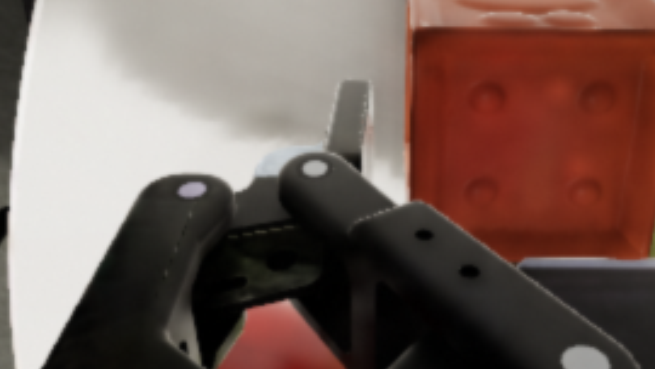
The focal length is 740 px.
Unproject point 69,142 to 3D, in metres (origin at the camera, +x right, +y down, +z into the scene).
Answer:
(-0.071, -0.012, 0.214)

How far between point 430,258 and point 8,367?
4.466ft

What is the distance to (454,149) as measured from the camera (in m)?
0.150

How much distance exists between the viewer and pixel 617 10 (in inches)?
6.02

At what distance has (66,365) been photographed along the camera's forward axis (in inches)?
3.34

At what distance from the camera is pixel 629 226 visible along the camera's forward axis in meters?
0.155

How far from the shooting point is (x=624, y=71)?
13.9 centimetres

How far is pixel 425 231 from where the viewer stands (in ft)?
0.311

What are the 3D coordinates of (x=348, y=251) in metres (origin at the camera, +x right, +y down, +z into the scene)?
(0.003, 0.009, 0.102)

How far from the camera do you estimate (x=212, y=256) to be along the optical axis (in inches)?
4.54

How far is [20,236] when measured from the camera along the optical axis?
0.762 ft

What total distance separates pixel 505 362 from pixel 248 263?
52mm

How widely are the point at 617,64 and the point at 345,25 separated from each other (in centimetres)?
7.6

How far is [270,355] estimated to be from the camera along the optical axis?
19.8 centimetres

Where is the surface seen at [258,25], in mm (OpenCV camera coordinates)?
(-18, -41, 192)
